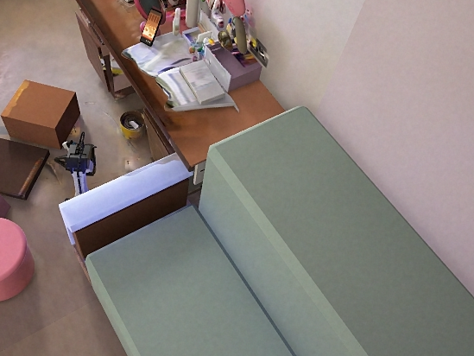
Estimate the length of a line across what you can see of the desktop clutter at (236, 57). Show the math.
Real span ≈ 40.2 cm
Opposite edges: (197, 21), (259, 78)
Span in the image = √((259 − 197)² + (78 − 21)²) = 84 px
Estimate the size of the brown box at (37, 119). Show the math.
Real span ≈ 31.9 cm
Opposite edges: (32, 142), (47, 85)
Span in the image = √((47 − 32)² + (142 − 85)²) = 59 px
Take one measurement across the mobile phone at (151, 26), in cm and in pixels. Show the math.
Real span ≈ 16.0 cm
Opposite edges: (145, 43), (157, 10)
Span in the image = √((157 − 145)² + (43 − 10)²) = 35 px
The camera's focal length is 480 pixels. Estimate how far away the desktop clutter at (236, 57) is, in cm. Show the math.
Distance = focal length × real span ÷ span in the image = 480 × 40.2 ÷ 84 = 229.7 cm
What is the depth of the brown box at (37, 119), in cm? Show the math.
Distance = focal length × real span ÷ span in the image = 480 × 31.9 ÷ 59 = 259.5 cm
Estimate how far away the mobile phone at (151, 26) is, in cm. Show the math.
Distance = focal length × real span ÷ span in the image = 480 × 16.0 ÷ 35 = 219.4 cm
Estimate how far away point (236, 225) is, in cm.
185.5
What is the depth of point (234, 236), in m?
1.92
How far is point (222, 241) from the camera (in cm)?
207.2
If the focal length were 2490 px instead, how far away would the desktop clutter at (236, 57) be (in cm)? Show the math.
Distance = focal length × real span ÷ span in the image = 2490 × 40.2 ÷ 84 = 1191.6 cm
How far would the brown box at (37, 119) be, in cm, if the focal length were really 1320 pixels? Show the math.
Distance = focal length × real span ÷ span in the image = 1320 × 31.9 ÷ 59 = 713.7 cm
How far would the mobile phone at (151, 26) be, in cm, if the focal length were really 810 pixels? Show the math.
Distance = focal length × real span ÷ span in the image = 810 × 16.0 ÷ 35 = 370.3 cm
